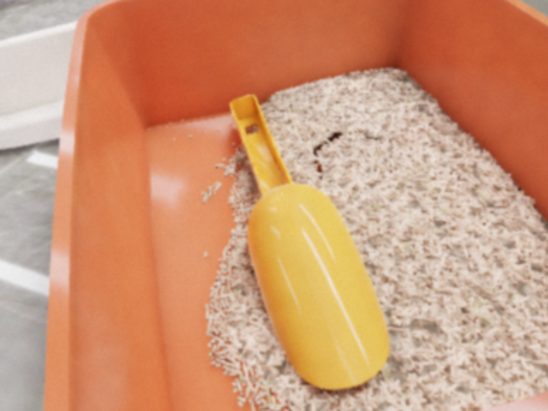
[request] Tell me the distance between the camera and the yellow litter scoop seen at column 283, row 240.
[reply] 0.274m
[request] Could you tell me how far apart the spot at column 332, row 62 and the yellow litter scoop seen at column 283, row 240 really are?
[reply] 0.218m
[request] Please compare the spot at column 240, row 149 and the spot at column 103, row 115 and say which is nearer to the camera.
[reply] the spot at column 103, row 115
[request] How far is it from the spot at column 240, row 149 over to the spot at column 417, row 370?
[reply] 0.209m
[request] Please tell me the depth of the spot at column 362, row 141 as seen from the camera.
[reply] 0.379m
